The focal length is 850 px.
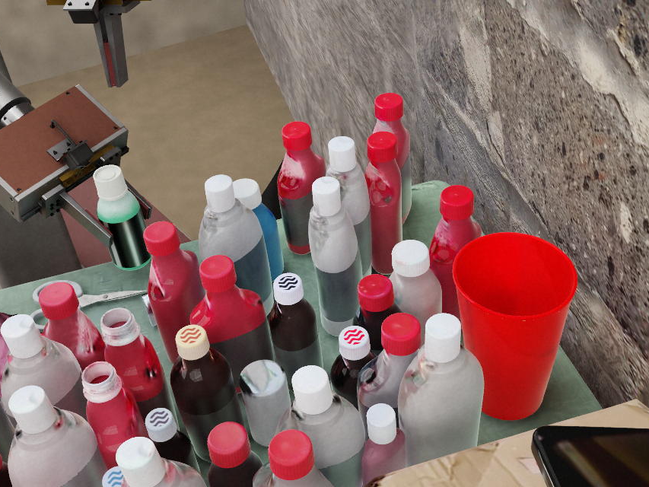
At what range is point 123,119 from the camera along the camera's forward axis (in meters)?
2.60

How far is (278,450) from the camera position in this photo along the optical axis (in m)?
0.59

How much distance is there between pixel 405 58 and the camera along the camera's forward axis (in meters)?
1.28

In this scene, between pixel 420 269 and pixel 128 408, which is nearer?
pixel 128 408

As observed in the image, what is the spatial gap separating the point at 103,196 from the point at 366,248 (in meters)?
0.28

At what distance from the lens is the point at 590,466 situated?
0.50m

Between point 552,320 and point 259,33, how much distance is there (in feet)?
7.39

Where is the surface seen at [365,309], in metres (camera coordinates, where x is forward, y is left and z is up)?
(0.746, -0.036, -0.058)

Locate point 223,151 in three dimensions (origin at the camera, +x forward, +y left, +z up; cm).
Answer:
(243.1, 28.9, 26.2)

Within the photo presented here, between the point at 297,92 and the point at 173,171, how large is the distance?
0.41 meters

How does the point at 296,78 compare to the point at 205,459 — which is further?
the point at 296,78

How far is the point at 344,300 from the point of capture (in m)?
0.84

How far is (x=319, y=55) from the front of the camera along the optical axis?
1889mm

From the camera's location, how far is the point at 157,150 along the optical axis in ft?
8.08

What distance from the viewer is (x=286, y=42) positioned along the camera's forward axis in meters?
2.30

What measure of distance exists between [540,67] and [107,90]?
2146mm
